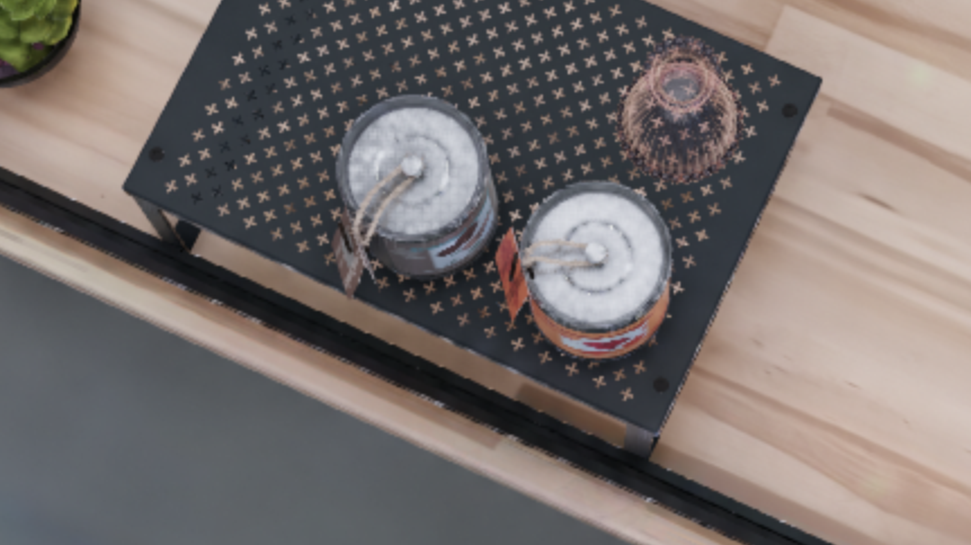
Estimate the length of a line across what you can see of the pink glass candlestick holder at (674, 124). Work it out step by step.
Real size ≈ 6.9 cm
Edges: (619, 141), (731, 85)
Size in pixels = √((731 − 619)² + (141 − 85)²) = 125 px
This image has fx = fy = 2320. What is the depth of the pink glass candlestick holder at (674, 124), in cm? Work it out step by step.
Distance from the camera = focal length × real size ÷ size in pixels = 2320 × 6.9 ÷ 125 = 128.1 cm
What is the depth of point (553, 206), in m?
1.171
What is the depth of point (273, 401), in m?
2.198
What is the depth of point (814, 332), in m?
1.381
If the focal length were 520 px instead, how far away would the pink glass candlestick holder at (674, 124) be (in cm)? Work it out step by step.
Distance from the camera = focal length × real size ÷ size in pixels = 520 × 6.9 ÷ 125 = 28.7 cm
